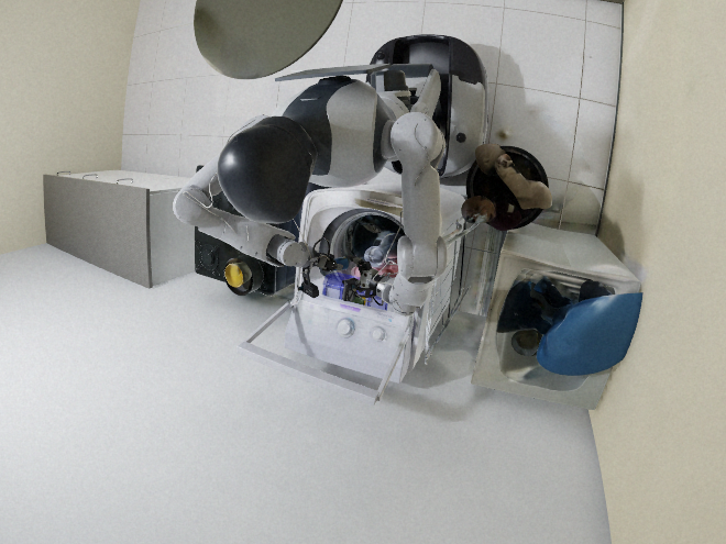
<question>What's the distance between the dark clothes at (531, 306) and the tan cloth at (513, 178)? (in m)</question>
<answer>0.59 metres</answer>
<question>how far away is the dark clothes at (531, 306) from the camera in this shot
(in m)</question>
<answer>1.28 metres</answer>
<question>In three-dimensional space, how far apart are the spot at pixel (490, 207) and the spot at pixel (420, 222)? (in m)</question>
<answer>0.84 metres</answer>
